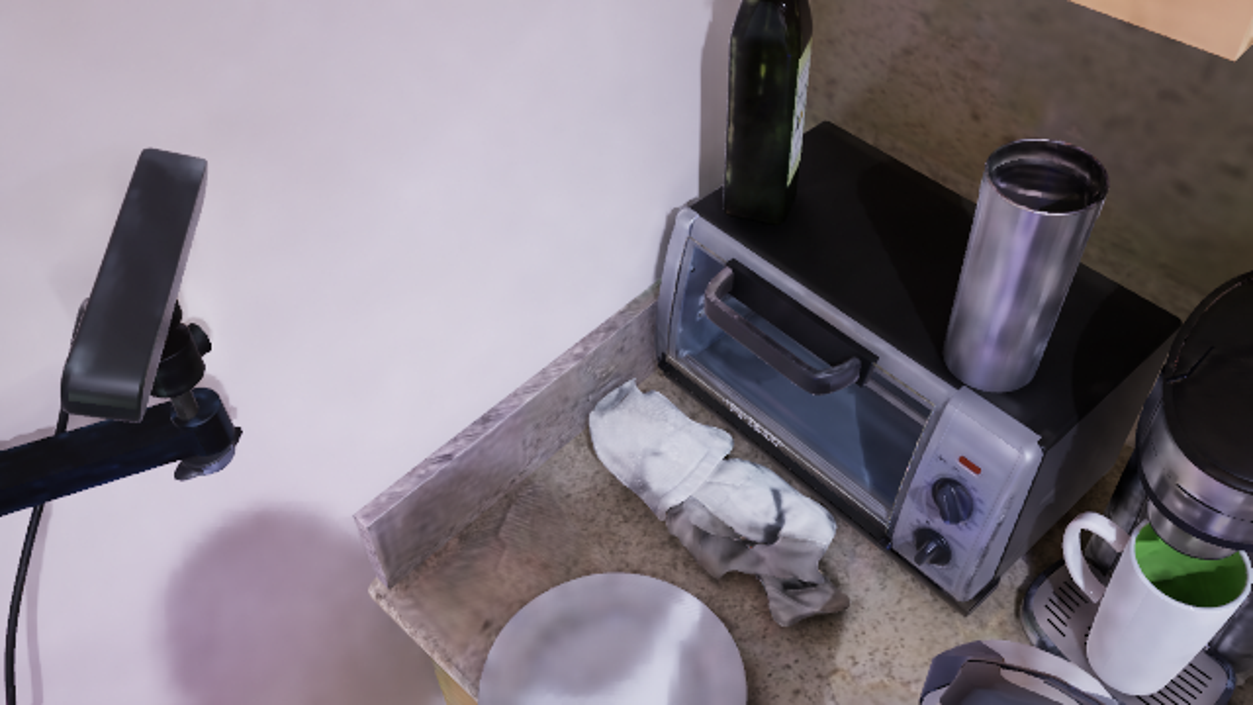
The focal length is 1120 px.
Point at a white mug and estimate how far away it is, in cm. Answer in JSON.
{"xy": [1183, 600], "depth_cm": 88.0}
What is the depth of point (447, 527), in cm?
102.4
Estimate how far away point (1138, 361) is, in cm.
87.9
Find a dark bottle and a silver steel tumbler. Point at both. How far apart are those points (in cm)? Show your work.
Dark bottle: at (756, 179), depth ~ 96.6 cm
Silver steel tumbler: at (1011, 237), depth ~ 74.7 cm
Difference in the image plane ~ 16.2 cm
Depth difference = 96.6 - 74.7 = 21.9 cm
Total distance = sqrt(difference in the image plane**2 + depth difference**2) = sqrt(16.2**2 + 21.9**2) = 27.2 cm
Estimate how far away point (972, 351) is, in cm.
83.8
